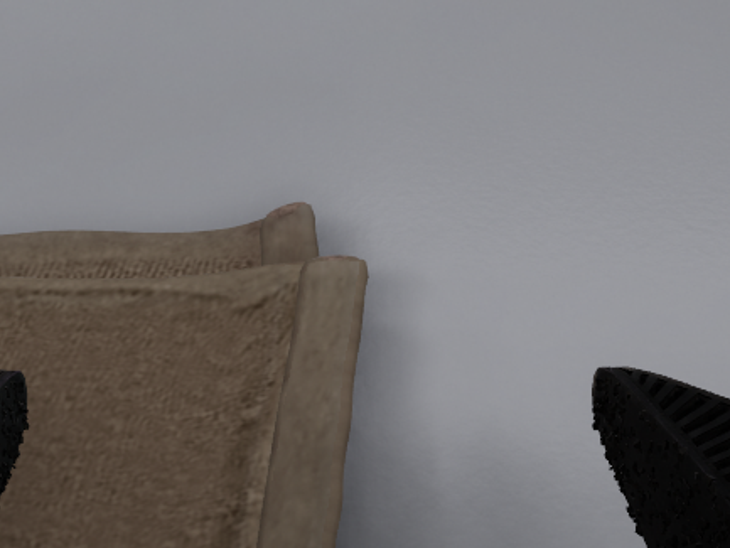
**Pick the nearer of the surface at (260,161) and the surface at (204,483).**
surface at (204,483)

**Is the surface at (651,150) nearer the camera than the surface at (520,496) is? Return a boolean.**
False

**Of the surface at (520,483) and the surface at (287,147), which lies nearer to the camera?**
surface at (520,483)

**i need the depth for the surface at (270,71)
Answer in millimeters.**
378

